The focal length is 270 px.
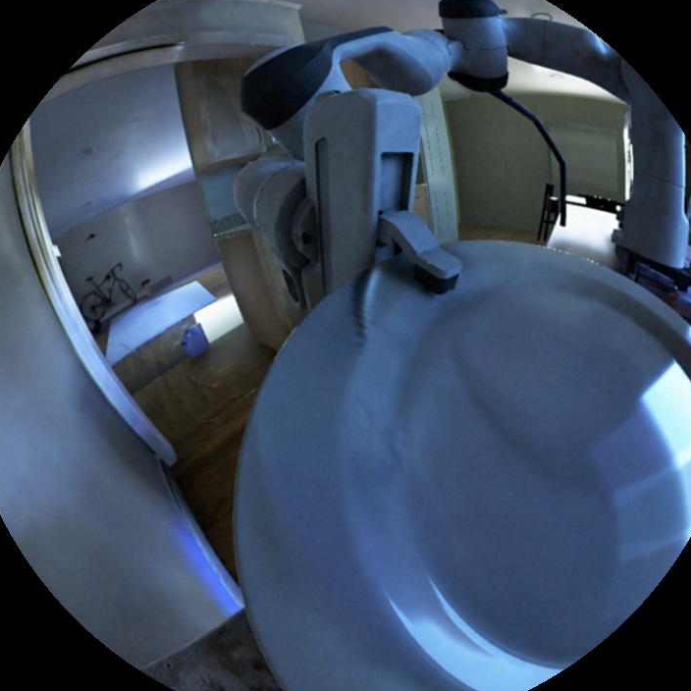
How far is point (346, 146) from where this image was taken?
0.367 ft

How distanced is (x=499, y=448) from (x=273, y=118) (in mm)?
275

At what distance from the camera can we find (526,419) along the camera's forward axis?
0.258ft

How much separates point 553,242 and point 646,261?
23.9cm

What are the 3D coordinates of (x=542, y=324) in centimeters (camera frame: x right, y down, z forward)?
(10.2, -1.1, 11.5)

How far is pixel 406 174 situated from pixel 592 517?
0.570ft

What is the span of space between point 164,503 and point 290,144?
1.217 meters

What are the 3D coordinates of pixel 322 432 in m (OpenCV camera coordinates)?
(-0.007, 0.025, 0.074)

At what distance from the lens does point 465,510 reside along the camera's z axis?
0.200 ft

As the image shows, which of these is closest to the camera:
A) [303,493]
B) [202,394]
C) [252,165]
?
[303,493]

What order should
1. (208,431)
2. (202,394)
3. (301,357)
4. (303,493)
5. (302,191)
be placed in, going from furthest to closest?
1. (202,394)
2. (208,431)
3. (302,191)
4. (301,357)
5. (303,493)

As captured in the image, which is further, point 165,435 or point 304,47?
point 165,435

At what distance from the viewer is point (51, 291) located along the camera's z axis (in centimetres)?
59.8

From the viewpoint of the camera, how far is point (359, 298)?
12.2cm

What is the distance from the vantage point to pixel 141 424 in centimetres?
103.4

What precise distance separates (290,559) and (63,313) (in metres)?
1.303

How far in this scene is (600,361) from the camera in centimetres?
9.0

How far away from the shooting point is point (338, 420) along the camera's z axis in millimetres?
77

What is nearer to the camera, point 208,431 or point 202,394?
point 208,431

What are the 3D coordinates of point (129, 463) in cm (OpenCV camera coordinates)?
(-82.5, 45.3, 72.8)

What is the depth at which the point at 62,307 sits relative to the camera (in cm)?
65.3

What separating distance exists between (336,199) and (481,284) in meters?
0.099
